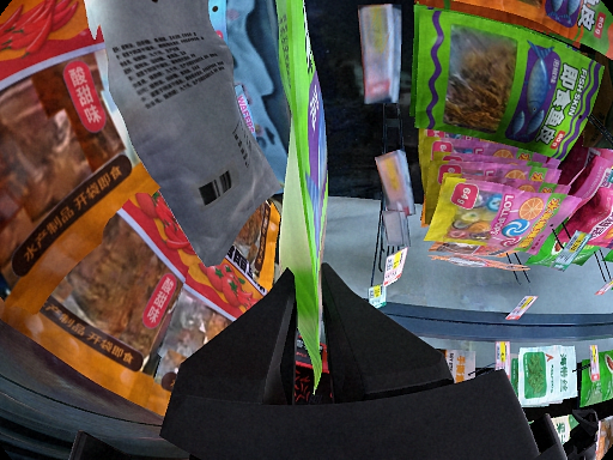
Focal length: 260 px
Q: Exercise: find the lateral displacement from the fingertips to the grey snack packet at <193, 163>. Answer in a sentence.
A: Seen from the wrist camera, the grey snack packet at <193, 163> is offset from the fingertips by 84 mm left.
Q: how far is the grey snack packet at <193, 163> in front of gripper along the direction its pointing
Answer in a sentence.
A: Projected onto the approach axis, the distance from the fingertips to the grey snack packet at <193, 163> comes to 87 mm.
Q: What's the approach distance from the fingertips to the orange packet at <141, 295>? Answer in a sentence.
A: Moving straight along its axis, the tool tip reaches the level of the orange packet at <141, 295> after 14 mm.
Q: How does the arm need to move the fingertips, in the gripper frame, to reach the price tag at <383, 17>? Answer in a sentence.
A: The gripper-frame move from the fingertips to the price tag at <383, 17> is 71 mm right, 155 mm up and 154 mm forward.
Q: Which side of the fingers is the candy packet at <492, 203> on, and how far over? Answer in a sentence.
A: To line the gripper up with the candy packet at <492, 203>, it needs to move 276 mm right.
